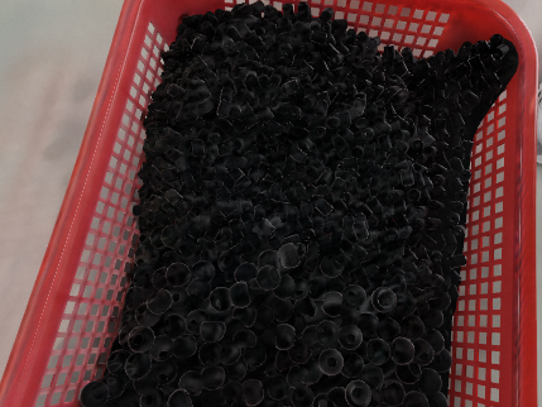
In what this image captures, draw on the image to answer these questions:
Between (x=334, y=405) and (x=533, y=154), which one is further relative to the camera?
(x=334, y=405)

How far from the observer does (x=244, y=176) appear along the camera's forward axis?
33.9 cm

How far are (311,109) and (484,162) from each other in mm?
137

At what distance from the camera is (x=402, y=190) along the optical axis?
0.334 m

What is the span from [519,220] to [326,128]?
0.503ft

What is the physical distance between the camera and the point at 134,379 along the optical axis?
0.329 m

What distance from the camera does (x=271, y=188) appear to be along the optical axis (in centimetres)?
34.8

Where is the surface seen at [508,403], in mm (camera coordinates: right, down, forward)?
(138, 116, 258)

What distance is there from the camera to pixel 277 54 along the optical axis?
355 mm

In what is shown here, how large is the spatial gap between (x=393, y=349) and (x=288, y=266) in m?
0.092

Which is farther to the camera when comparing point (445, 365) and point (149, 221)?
point (149, 221)

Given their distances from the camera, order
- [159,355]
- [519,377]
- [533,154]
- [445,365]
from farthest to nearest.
[159,355] > [445,365] > [533,154] > [519,377]

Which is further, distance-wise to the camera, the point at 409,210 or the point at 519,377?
the point at 409,210

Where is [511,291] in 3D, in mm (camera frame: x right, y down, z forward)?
(149, 54, 273)

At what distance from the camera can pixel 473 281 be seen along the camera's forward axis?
314 millimetres

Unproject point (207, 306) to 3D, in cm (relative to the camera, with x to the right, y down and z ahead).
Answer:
(-4.6, 7.5, 33.8)

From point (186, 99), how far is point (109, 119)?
63 mm

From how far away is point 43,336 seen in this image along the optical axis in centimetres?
27.5

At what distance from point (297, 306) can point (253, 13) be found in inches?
9.04

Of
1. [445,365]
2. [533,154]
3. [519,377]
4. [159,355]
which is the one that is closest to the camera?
[519,377]

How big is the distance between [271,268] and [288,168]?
7.9cm

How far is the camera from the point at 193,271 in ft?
1.117

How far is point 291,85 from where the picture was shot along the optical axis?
1.098ft
